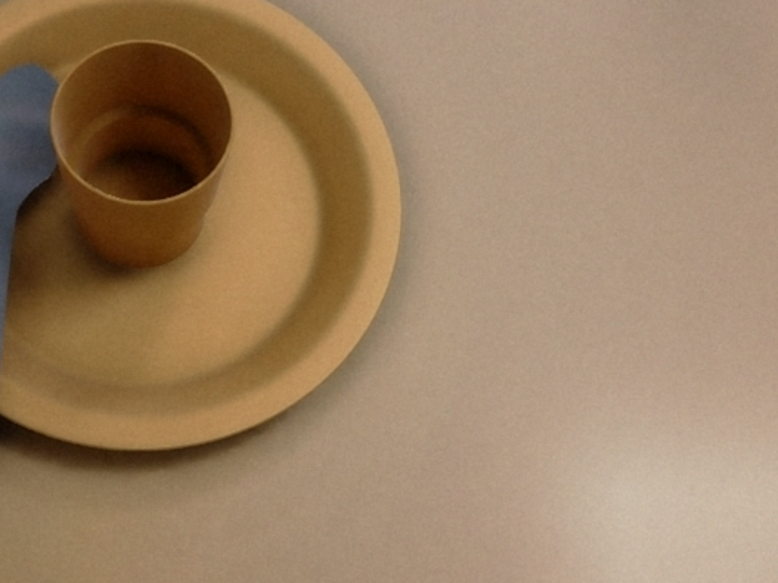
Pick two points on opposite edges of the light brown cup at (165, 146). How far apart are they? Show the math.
Actual size ≈ 5.3 cm
Edge pixels: (62, 174), (234, 128)
Apparent size = sqrt((234 - 62)^2 + (174 - 128)^2) = 178 px
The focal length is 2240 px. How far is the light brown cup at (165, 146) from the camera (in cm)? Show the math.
Distance from the camera = focal length * actual size / apparent size = 2240 * 5.3 / 178 = 66.7 cm
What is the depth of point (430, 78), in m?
0.762
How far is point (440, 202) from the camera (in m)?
0.744
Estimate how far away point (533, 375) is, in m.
0.725
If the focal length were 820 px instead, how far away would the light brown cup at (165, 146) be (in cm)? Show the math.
Distance from the camera = focal length * actual size / apparent size = 820 * 5.3 / 178 = 24.4 cm
